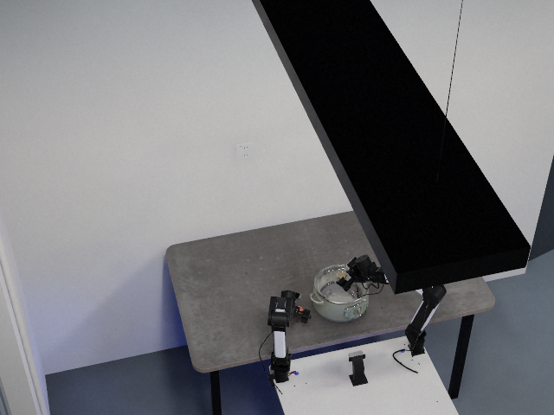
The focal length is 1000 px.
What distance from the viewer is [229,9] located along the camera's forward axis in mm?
3968

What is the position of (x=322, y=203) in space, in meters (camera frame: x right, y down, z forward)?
(0.220, -0.019, 4.825)

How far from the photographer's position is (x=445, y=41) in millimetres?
4367

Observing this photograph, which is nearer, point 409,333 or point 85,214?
point 409,333

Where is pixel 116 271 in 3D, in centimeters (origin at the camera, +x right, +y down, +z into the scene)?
(-76.5, 30.3, 475.5)

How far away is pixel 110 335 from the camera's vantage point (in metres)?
5.04

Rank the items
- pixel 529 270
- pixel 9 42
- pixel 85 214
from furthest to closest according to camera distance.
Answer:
pixel 529 270, pixel 85 214, pixel 9 42

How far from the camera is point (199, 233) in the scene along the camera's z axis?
15.548 feet

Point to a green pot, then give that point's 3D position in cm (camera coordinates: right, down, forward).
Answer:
(360, 306), at (36.2, 42.9, 430.4)

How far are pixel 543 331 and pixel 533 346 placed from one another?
12.3 cm

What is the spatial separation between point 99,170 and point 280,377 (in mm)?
1189

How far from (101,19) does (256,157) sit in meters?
1.02

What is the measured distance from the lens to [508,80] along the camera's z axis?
4619 millimetres

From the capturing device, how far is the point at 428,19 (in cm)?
426.1

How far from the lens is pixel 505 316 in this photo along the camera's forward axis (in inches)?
212.28

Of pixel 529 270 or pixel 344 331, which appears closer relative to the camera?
pixel 344 331

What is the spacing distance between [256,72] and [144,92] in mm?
477

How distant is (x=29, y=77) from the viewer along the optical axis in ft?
12.89
